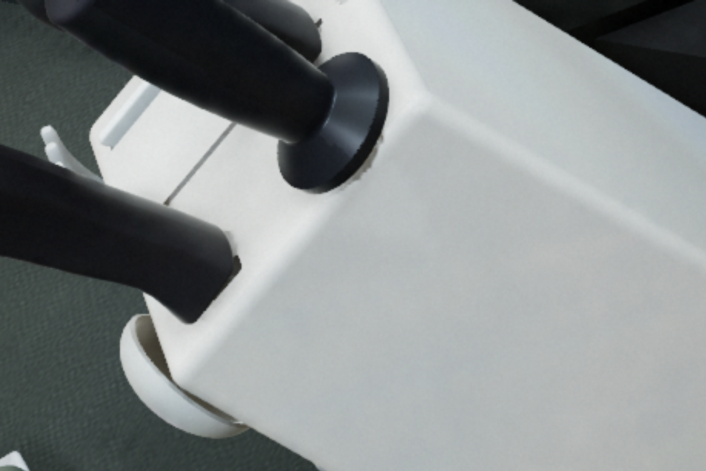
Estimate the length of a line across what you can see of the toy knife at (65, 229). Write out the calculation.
Real size ≈ 1.5 cm
Endpoints: (52, 269), (83, 175)
Size in the image = √((83 - 52)² + (269 - 175)²) = 99 px
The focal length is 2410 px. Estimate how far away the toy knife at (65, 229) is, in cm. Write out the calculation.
Distance = focal length · real size / size in the image = 2410 · 1.5 / 99 = 36.5 cm
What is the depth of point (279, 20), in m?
0.38
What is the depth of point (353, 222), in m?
0.38
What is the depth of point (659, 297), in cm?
40.5
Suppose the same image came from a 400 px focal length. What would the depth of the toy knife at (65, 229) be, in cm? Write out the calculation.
Distance = focal length · real size / size in the image = 400 · 1.5 / 99 = 6.1 cm
